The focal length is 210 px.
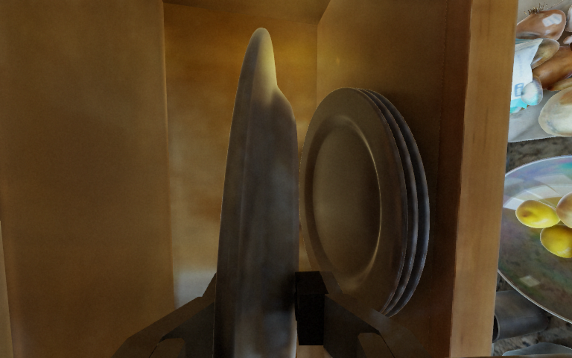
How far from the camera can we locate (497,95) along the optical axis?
14.7 cm

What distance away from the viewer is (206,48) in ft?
1.257

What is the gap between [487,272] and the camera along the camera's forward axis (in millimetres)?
157

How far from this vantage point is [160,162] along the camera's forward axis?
34.5 centimetres

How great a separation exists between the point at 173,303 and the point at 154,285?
0.113 m

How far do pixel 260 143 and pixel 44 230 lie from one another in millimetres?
184

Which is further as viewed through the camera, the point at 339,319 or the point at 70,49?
the point at 70,49

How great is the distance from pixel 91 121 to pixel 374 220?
0.923ft

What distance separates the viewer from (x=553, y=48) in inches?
15.12

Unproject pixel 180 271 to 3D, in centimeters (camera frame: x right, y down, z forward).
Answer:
(-20.6, 18.0, 40.1)

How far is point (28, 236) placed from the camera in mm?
133

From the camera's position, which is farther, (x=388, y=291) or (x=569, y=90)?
(x=569, y=90)

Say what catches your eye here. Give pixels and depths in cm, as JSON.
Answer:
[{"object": "yellow lemon", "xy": [523, 212], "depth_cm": 43.1}, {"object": "brown onion", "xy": [535, 25], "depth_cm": 41.6}, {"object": "plate", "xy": [238, 320], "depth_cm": 4.5}]

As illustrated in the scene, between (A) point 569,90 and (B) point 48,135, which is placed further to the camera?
(A) point 569,90

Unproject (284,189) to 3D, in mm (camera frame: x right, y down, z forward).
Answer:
(-1, 4, 83)

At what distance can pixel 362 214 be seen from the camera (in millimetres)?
221

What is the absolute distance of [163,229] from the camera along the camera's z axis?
0.354 metres

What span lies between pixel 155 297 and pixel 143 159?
0.213 meters
